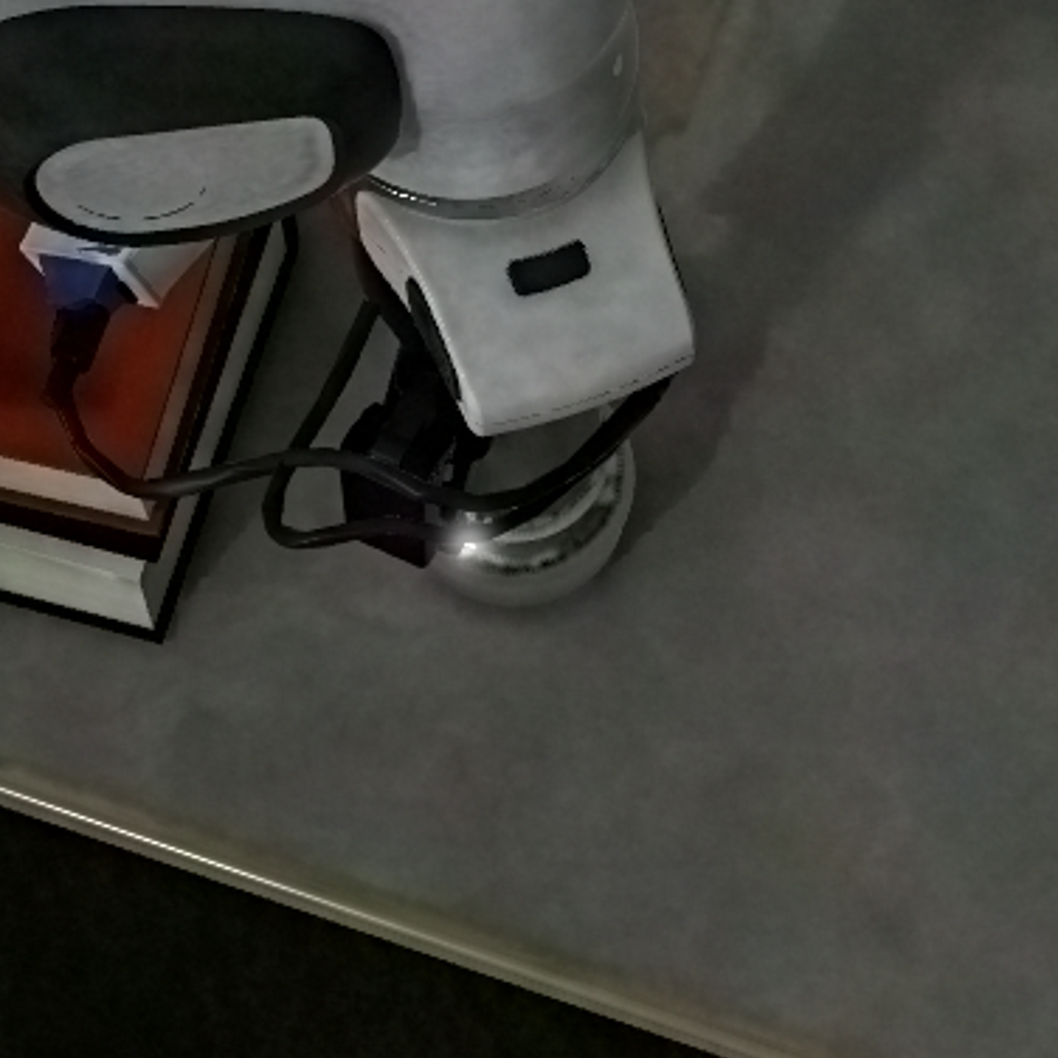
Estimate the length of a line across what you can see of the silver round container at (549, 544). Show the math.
Physical span ≈ 6.7 cm
Edges: (464, 595), (632, 496)
Apparent span = √((632 - 464)² + (595 - 496)²) = 195 px
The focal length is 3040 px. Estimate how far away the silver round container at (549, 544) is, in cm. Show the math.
Depth = focal length · physical span / apparent span = 3040 · 6.7 / 195 = 104.5 cm
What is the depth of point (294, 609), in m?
1.042
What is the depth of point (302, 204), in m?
0.729
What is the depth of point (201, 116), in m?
0.685
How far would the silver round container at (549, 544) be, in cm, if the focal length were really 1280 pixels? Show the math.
Depth = focal length · physical span / apparent span = 1280 · 6.7 / 195 = 44.0 cm
